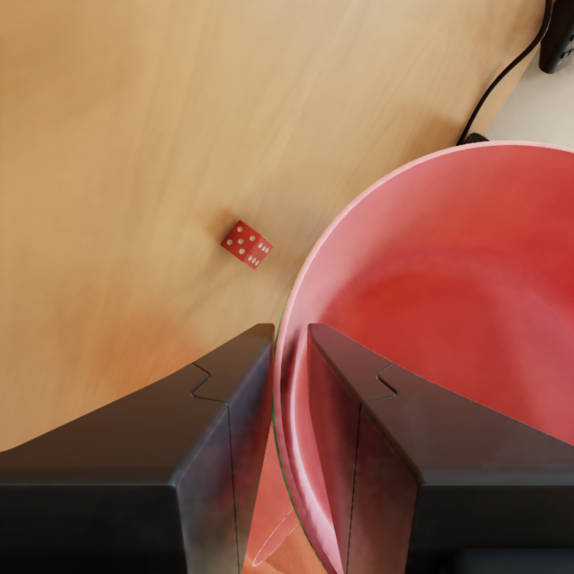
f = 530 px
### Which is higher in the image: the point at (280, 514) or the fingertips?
the fingertips

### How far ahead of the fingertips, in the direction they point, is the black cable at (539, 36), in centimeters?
25.2 cm

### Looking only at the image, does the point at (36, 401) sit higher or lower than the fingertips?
lower

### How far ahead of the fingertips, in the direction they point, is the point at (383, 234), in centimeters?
2.7 cm

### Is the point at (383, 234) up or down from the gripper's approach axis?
up

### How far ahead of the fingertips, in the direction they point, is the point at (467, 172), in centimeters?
2.7 cm

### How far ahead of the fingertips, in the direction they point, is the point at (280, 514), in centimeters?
8.7 cm

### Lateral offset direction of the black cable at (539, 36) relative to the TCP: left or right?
right

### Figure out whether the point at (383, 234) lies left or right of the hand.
right

